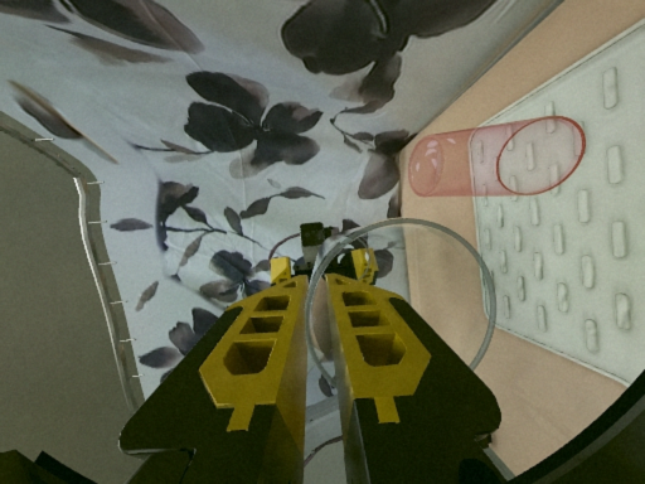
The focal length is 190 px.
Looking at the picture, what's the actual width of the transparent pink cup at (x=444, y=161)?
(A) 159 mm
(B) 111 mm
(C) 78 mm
C
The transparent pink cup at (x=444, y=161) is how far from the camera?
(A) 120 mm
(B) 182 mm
B
